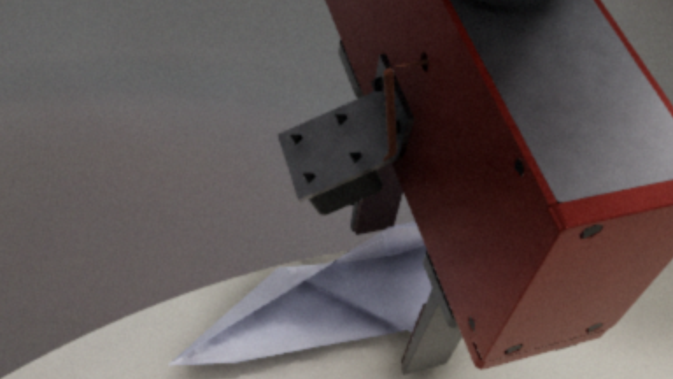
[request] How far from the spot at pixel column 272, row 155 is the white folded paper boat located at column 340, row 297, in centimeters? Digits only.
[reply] 92
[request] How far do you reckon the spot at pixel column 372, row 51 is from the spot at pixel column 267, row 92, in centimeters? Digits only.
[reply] 109
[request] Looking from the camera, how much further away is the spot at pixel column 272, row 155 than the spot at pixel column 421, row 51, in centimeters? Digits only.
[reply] 104
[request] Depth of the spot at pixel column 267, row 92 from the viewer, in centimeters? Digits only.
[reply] 132
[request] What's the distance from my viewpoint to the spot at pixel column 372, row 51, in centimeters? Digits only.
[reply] 25
